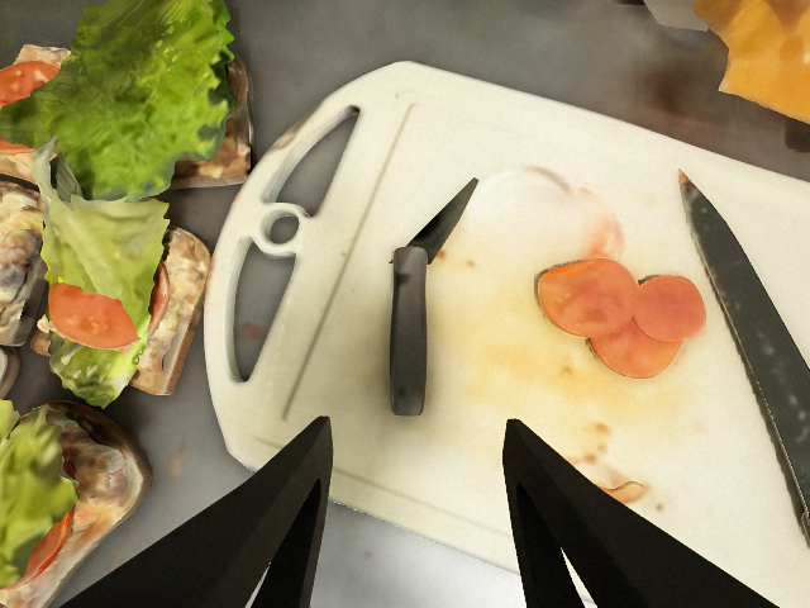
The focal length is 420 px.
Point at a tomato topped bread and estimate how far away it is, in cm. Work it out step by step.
Location: (160, 374)
Edge pixels: (154, 393), (192, 234)
Apparent size = √((192 − 154)² + (393 − 234)²) = 163 px
Actual size ≈ 9.7 cm
Depth = focal length × actual size / apparent size = 420 × 9.7 / 163 = 25.0 cm
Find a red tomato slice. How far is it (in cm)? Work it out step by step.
Location: (630, 357)
Edge pixels: (603, 335), (666, 366)
Apparent size = √((666 − 603)² + (366 − 335)²) = 70 px
Actual size ≈ 3.7 cm
Depth = focal length × actual size / apparent size = 420 × 3.7 / 70 = 22.2 cm
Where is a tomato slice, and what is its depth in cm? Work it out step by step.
Location: (95, 317)
Edge pixels: (49, 305), (137, 334)
Apparent size = √((137 − 49)² + (334 − 305)²) = 93 px
Actual size ≈ 5.4 cm
Depth = focal length × actual size / apparent size = 420 × 5.4 / 93 = 24.4 cm
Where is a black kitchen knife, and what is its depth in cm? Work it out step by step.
Location: (747, 303)
Edge pixels: (744, 354), (790, 336)
Apparent size = √((790 − 744)² + (354 − 336)²) = 49 px
Actual size ≈ 2.9 cm
Depth = focal length × actual size / apparent size = 420 × 2.9 / 49 = 24.9 cm
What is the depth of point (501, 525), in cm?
22.4
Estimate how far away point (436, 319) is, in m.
0.246
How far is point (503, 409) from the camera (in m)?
0.236
